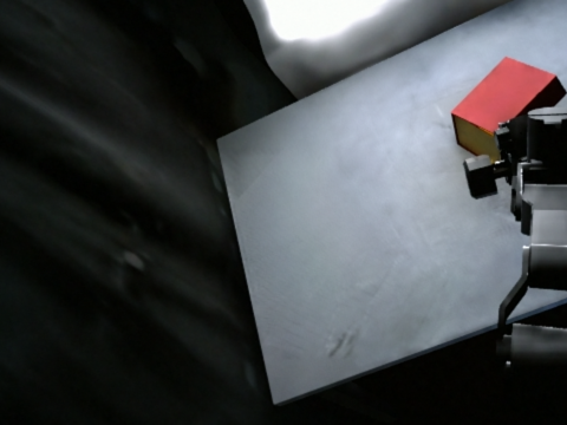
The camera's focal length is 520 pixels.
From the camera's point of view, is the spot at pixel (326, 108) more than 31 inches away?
yes
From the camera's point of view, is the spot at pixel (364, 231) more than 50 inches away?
no
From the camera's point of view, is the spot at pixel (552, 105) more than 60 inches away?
no
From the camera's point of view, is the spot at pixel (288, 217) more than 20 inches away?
yes
